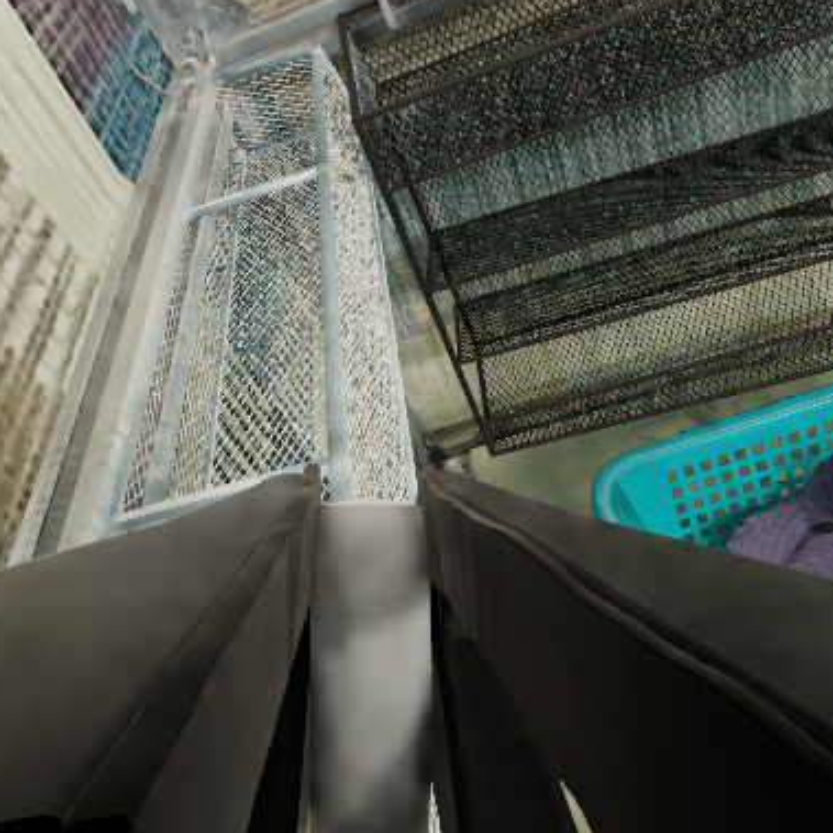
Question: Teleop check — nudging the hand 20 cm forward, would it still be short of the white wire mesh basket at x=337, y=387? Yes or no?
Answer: no

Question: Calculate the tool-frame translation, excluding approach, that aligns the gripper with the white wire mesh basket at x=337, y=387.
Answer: left by 0.3 cm and down by 3.0 cm

